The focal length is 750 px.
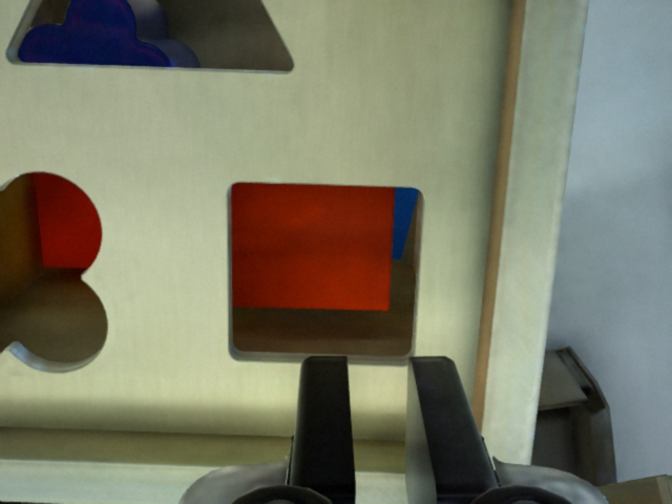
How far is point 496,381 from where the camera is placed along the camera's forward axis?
0.429 feet

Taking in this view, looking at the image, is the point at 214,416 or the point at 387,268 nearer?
the point at 214,416

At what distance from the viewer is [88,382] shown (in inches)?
5.66

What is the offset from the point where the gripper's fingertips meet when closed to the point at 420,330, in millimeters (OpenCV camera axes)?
(9, -10, 27)

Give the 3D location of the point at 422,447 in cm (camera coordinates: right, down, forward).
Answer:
(1.0, 2.4, 9.0)

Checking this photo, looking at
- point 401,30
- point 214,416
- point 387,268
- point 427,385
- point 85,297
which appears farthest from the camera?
point 85,297

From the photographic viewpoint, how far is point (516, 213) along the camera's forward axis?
0.401ft

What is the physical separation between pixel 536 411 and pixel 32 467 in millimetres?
92

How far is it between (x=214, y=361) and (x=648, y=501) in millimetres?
114

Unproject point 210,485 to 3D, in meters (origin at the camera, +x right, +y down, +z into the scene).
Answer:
(-0.014, 0.026, 0.082)

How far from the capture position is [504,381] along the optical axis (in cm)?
13.1

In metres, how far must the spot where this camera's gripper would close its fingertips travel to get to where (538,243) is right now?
0.039

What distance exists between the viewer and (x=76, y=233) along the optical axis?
226 millimetres

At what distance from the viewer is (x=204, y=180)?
132 mm

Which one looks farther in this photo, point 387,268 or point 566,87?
point 387,268

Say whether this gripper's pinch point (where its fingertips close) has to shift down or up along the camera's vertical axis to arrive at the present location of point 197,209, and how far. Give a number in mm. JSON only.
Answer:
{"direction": "up", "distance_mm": 32}

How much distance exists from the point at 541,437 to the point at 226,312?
0.168m

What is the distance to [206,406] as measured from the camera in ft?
0.476

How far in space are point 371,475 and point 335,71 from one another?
72 mm

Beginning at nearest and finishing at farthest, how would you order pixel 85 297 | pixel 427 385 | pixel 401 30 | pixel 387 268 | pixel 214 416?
pixel 427 385 → pixel 401 30 → pixel 214 416 → pixel 387 268 → pixel 85 297

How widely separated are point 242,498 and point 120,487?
77 mm

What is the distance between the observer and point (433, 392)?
9.7cm

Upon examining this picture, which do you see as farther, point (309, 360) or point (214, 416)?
point (214, 416)

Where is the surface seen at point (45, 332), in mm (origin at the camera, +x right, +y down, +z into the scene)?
(-74, 21, 192)

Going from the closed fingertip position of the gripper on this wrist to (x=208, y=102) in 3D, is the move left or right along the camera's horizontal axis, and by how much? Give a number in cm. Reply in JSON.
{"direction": "left", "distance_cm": 2.8}

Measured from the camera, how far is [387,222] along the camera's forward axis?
0.534ft

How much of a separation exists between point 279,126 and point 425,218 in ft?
0.101
